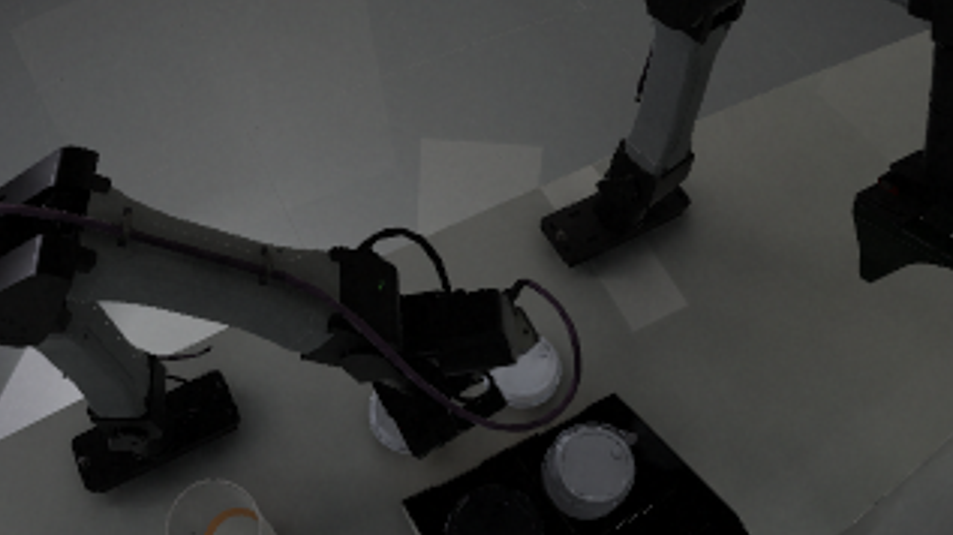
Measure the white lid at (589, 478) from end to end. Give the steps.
Real size ≈ 9.0 cm
Edge pixels: (587, 513), (593, 427)
Size in the image = √((593 − 587)² + (513 − 427)²) = 86 px
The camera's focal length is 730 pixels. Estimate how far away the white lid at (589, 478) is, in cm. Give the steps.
Depth = focal length × real size / size in the image = 730 × 9.0 / 86 = 76.4 cm
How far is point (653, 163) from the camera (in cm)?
73.6
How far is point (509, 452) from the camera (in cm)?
75.2
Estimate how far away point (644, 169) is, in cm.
75.3
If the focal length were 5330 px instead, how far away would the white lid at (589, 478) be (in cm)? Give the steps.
Depth = focal length × real size / size in the image = 5330 × 9.0 / 86 = 557.8 cm
